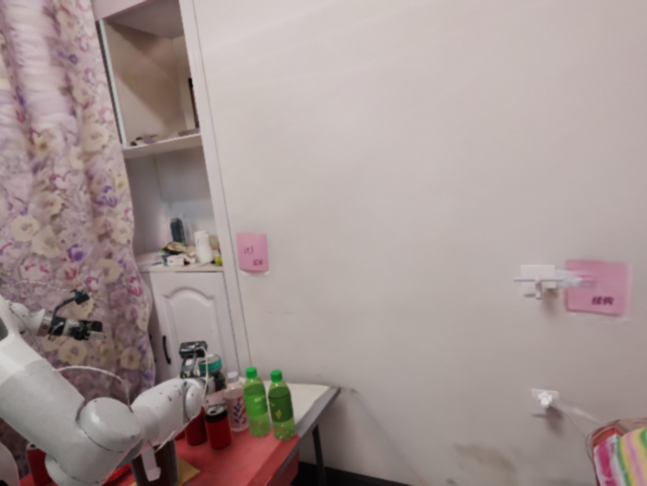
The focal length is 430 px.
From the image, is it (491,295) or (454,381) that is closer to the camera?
(491,295)

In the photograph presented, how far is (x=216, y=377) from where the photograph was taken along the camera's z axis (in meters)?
1.188

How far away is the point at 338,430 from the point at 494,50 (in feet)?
4.519

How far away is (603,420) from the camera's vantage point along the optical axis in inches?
47.44

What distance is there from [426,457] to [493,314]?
58.2 centimetres

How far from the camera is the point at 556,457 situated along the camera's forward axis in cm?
128.3

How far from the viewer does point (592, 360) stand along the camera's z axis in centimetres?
118.7

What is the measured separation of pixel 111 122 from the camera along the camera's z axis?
1797 mm

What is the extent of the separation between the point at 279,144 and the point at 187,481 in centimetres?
105.2

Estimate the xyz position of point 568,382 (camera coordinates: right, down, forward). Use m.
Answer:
(0.706, 0.400, 1.226)

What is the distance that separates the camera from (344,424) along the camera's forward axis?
1.611 metres

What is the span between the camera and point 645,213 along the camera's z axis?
3.501 feet

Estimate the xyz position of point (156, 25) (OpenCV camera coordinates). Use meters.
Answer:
(-0.723, -0.939, 1.882)

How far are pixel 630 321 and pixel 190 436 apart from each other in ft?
4.154

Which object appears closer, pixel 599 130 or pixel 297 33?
pixel 599 130

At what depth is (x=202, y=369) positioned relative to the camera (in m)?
1.212

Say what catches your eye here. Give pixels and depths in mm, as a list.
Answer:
- green bottle (250, 388): 1256 mm
- red can (221, 418): 1237 mm
- pink sticky note (251, 260): 1646 mm

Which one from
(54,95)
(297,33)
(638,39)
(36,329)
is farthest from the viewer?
(54,95)
